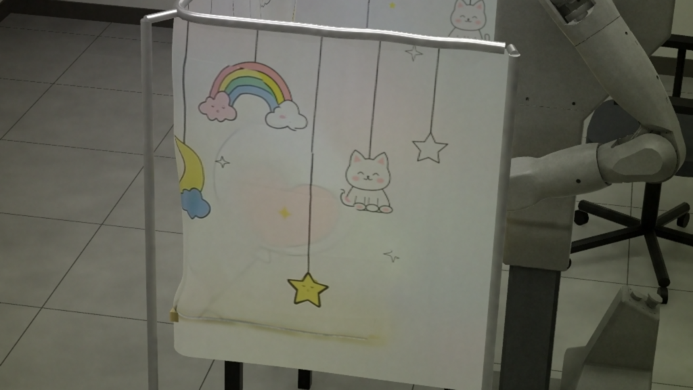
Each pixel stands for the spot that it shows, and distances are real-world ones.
Euclidean distance the spot at pixel (685, 342) to the spot at pixel (116, 275):
1.8 m.
closest to lens, the spot at pixel (488, 307) or the spot at pixel (685, 342):
The spot at pixel (488, 307).
point-to-point distance the spot at pixel (547, 343)–the spot at pixel (1, 263):
2.1 m.
the spot at pixel (488, 307) to the spot at pixel (505, 280) straight line:
2.0 m.
the spot at pixel (1, 263) z-depth:
5.3 m.
